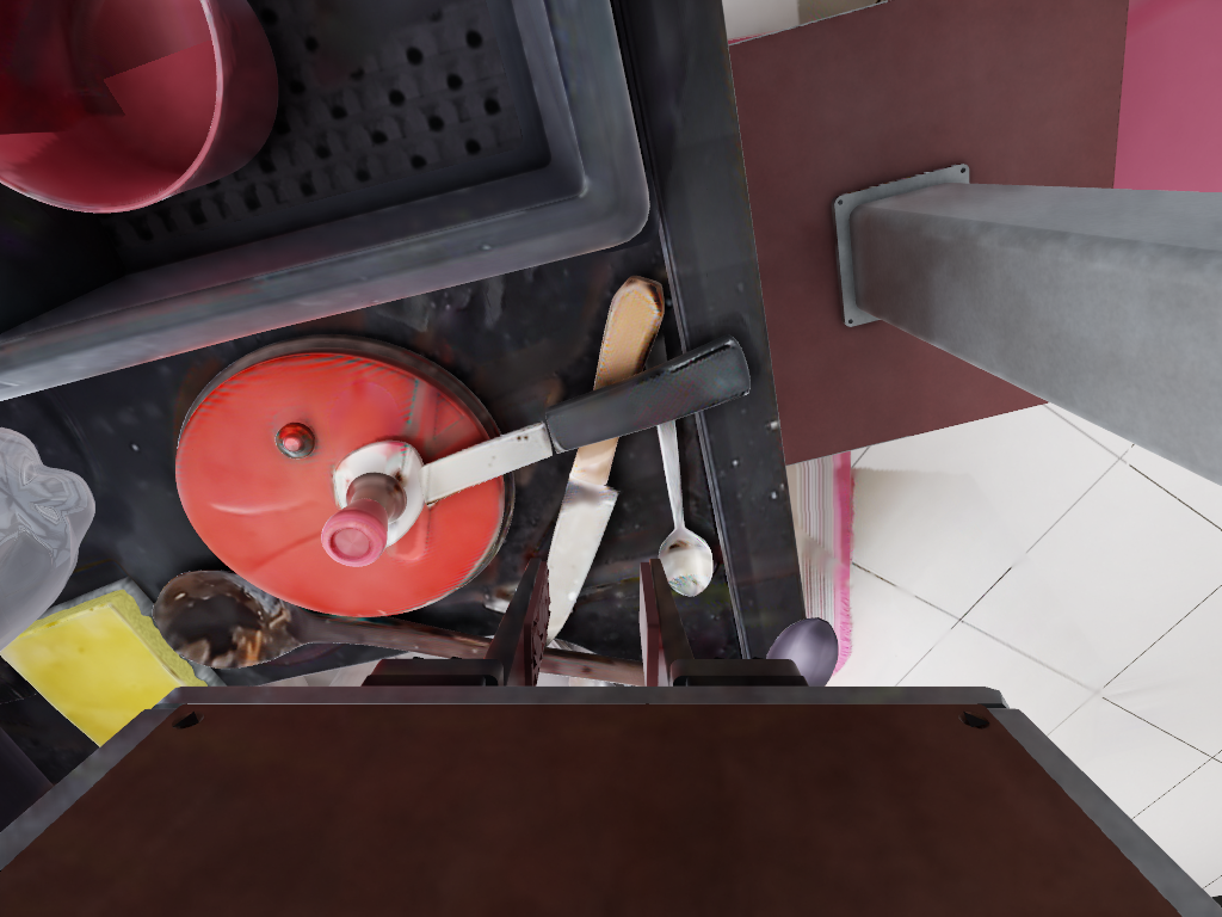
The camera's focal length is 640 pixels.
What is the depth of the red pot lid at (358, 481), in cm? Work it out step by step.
True size ~ 17.1 cm
Edge pixels: (198, 395), (495, 555)
Size in pixels = sqrt((495 - 198)**2 + (555 - 395)**2) = 337 px
Distance from the camera = focal length * true size / size in pixels = 640 * 17.1 / 337 = 32.5 cm
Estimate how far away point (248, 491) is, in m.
0.33
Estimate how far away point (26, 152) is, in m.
0.23
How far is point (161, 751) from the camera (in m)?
0.10
